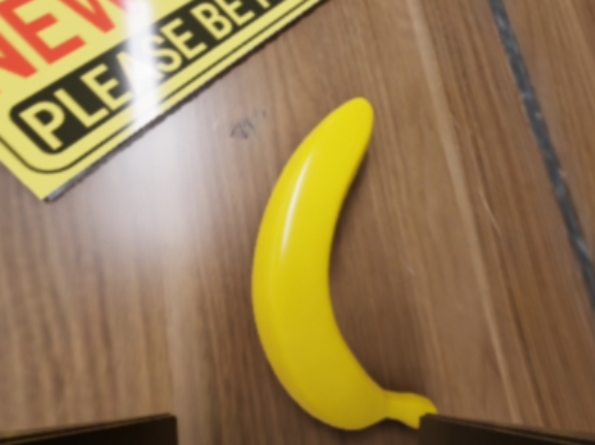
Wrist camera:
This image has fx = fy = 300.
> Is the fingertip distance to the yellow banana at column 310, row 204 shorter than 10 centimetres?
Yes
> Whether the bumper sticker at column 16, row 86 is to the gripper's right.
No
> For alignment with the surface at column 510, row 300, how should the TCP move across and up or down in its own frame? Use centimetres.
It's 12.9 centimetres to the right and 2.6 centimetres down.
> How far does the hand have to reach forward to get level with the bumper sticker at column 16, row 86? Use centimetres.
Estimated 7.8 centimetres.
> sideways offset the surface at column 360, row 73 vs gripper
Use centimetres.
Around 3.8 centimetres to the right.
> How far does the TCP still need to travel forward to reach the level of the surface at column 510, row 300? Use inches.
I'd say 4.3 inches.
